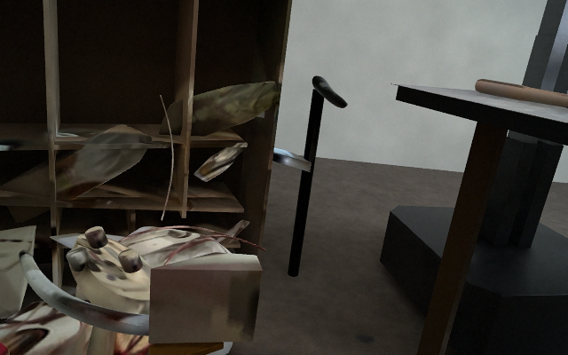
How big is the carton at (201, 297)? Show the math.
Actual size ≈ 12.3 cm
Edge pixels: (150, 297), (258, 297)
Size in the image = 258 − 150 = 108 px
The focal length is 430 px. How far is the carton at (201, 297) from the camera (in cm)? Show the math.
Depth = focal length × actual size / size in the image = 430 × 12.3 / 108 = 49.0 cm
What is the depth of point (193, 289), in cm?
48.9
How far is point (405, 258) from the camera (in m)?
1.476
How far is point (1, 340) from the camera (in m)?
0.880
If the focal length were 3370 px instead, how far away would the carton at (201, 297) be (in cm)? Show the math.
Depth = focal length × actual size / size in the image = 3370 × 12.3 / 108 = 383.8 cm
